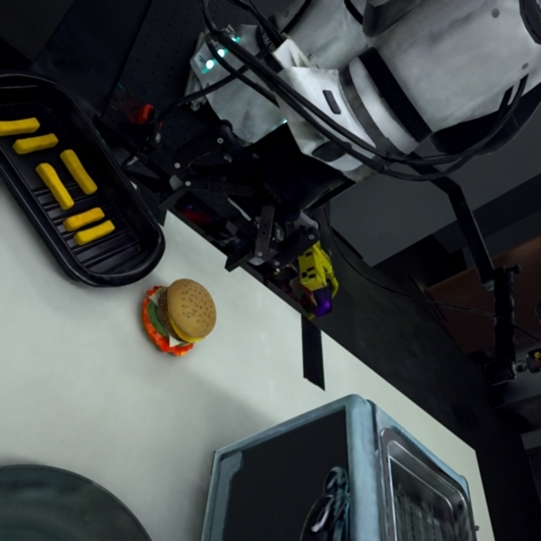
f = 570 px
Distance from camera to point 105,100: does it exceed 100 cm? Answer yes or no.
no
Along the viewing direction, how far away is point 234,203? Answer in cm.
approximately 52.4 cm
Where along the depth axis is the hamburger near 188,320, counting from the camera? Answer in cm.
approximately 58.7 cm
